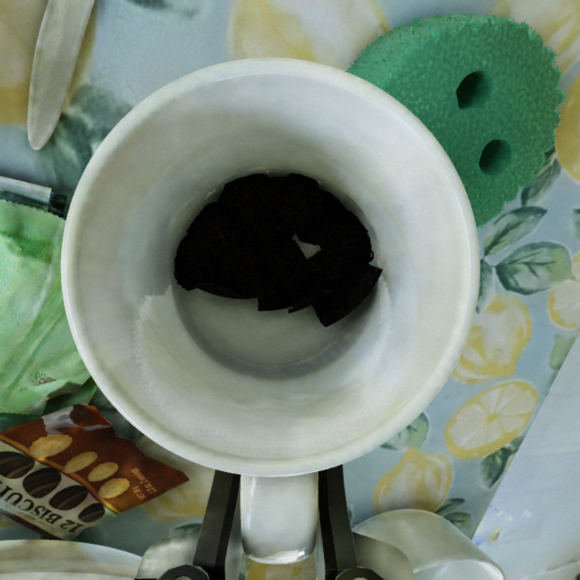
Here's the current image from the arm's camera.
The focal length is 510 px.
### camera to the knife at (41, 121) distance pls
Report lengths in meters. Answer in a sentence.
In camera coordinates, the knife at (41, 121) has a depth of 0.204 meters.

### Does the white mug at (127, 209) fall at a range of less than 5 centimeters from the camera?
No.

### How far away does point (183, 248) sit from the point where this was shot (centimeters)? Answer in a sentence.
The distance between the lens and point (183, 248) is 18.6 centimeters.

